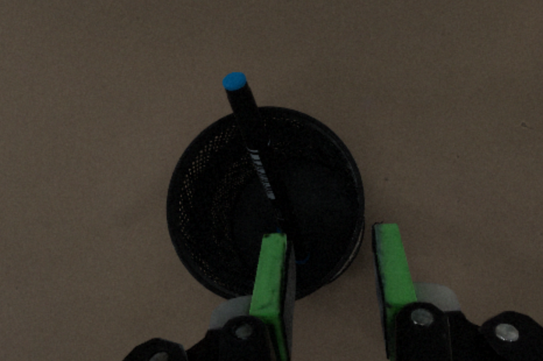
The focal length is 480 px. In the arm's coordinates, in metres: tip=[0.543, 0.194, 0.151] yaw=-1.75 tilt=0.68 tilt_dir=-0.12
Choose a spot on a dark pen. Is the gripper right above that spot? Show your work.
Dark pen: pixel (251, 120)
Going straight down, the gripper lands at: (347, 258)
Gap right in the picture ≈ -0.030 m
Gap up in the picture ≈ 0.055 m
Picture right, in the arm's axes = (cos(yaw), sin(yaw)) = (cos(-1.75), sin(-1.75)) = (-0.178, -0.984)
Picture up, in the arm's axes = (-sin(yaw), cos(yaw)) = (0.984, -0.178)
Move = gap right × picture right + gap up × picture up = -0.030 × (-0.178, -0.984) + 0.055 × (0.984, -0.178) = (0.059, 0.020) m
Goal = tip + move = (0.543, 0.194) + (0.059, 0.020) = (0.602, 0.214) m
Length of the move = √(0.059² + 0.020²) = 0.062 m
Lined up (within 0.02 m)? 0.062 ≥ 0.02, so no
